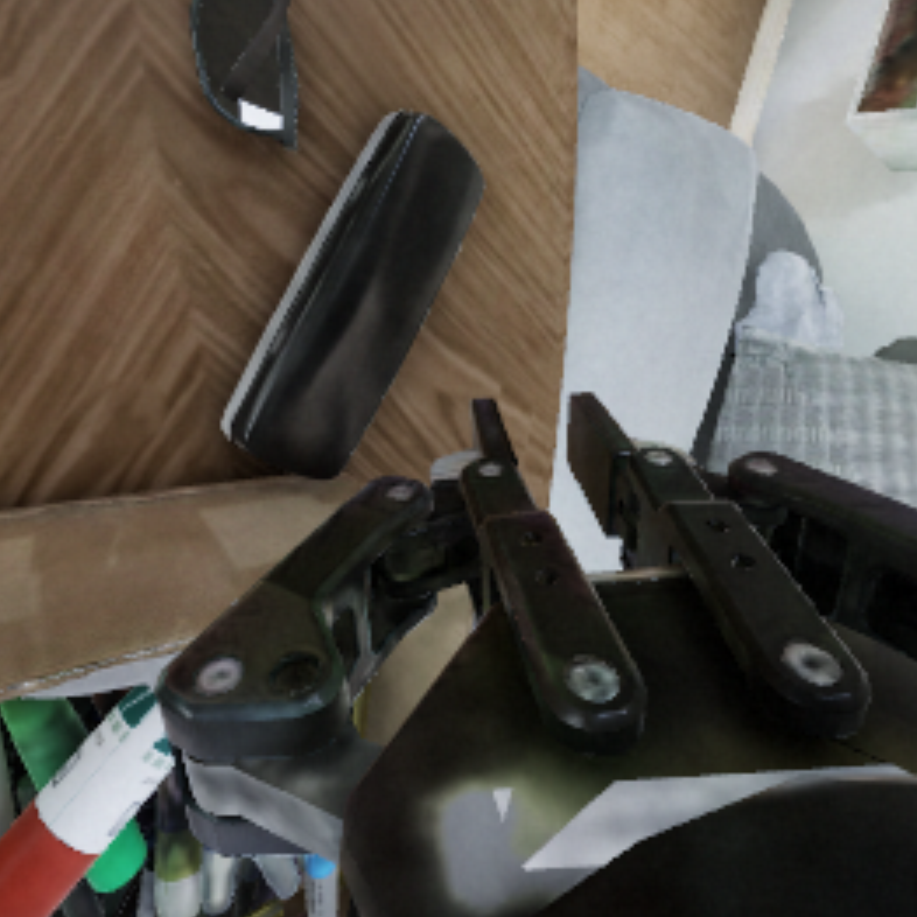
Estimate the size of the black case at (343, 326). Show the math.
True span ≈ 15.6 cm
Opposite edges: (274, 465), (444, 126)
Span in the image = √((444 − 274)² + (465 − 126)²) = 379 px
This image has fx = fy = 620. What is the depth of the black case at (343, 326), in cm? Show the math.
Distance from the camera = focal length × true span ÷ span in the image = 620 × 15.6 ÷ 379 = 25.5 cm
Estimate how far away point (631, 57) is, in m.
1.675
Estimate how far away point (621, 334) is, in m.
0.720
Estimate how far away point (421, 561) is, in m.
0.122
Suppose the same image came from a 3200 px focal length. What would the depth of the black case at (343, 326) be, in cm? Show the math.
Distance from the camera = focal length × true span ÷ span in the image = 3200 × 15.6 ÷ 379 = 131.7 cm
